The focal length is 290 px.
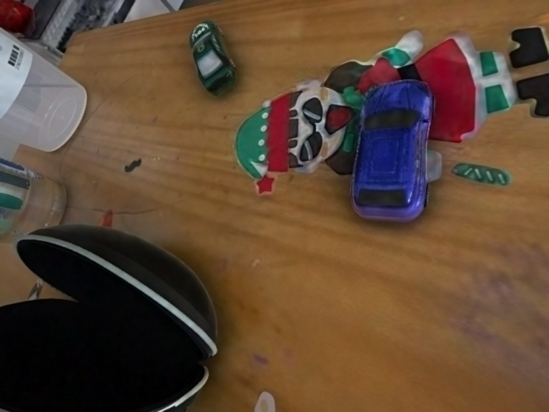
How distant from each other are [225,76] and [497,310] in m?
0.203

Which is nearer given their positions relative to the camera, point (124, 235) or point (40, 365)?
point (124, 235)

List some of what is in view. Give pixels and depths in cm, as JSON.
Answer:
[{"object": "dark green toy car", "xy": [206, 56], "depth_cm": 20.7}, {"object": "blue toy car", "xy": [397, 108], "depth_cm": 12.8}]

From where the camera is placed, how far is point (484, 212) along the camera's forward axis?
12.0 cm

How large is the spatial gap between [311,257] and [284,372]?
5.7 centimetres

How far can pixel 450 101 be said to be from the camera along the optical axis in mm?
139

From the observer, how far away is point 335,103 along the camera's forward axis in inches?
6.64

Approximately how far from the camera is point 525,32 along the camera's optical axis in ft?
0.434

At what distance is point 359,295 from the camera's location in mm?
133

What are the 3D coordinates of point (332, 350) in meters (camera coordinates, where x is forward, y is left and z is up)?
(0.131, -0.027, -0.066)

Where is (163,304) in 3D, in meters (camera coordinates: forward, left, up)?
(0.125, 0.049, -0.043)

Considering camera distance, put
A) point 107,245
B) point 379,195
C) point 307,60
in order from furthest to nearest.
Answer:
point 307,60, point 107,245, point 379,195

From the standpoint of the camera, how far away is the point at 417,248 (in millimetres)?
127

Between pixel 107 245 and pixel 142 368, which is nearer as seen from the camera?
pixel 107 245

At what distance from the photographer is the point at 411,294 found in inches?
4.86

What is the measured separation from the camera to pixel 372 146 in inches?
4.93

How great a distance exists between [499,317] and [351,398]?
67 millimetres

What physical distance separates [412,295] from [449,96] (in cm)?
9.7
